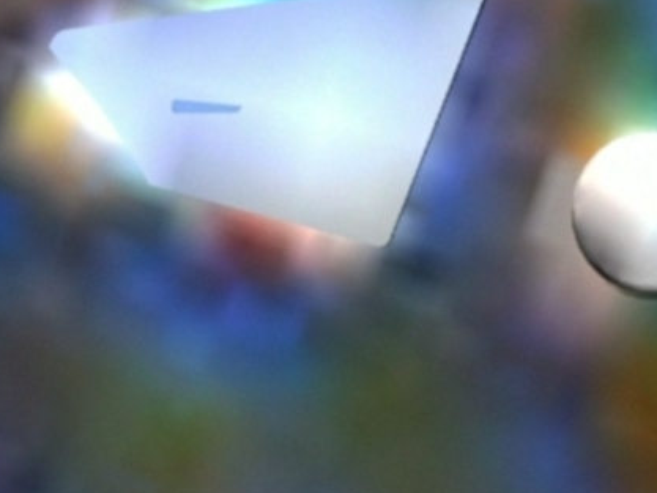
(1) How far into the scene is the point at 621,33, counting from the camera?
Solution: The camera is 28.2 centimeters from the point at 621,33.
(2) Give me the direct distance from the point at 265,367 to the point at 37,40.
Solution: roughly 3.8 centimeters
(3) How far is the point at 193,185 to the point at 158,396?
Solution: roughly 2.0 centimeters
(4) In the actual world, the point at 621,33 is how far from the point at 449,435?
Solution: roughly 3.8 centimeters
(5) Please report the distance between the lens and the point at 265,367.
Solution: I'd say 29.0 centimeters.
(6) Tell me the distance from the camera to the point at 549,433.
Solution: Depth: 28.2 centimeters.
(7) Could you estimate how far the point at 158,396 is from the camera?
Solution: Maybe 29.3 centimeters.
